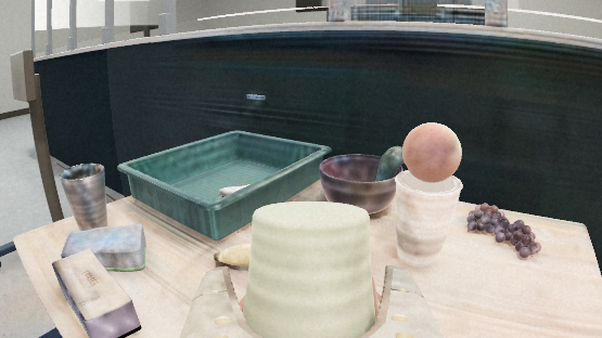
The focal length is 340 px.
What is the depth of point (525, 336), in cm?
24.9
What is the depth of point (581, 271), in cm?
32.3
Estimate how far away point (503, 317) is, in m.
0.282
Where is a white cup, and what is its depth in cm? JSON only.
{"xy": [418, 248], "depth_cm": 38.3}
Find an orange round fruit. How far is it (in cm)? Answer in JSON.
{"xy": [432, 144], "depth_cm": 35.3}
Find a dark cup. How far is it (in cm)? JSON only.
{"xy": [88, 206], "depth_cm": 42.6}
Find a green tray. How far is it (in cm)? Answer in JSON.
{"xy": [201, 163], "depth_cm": 73.1}
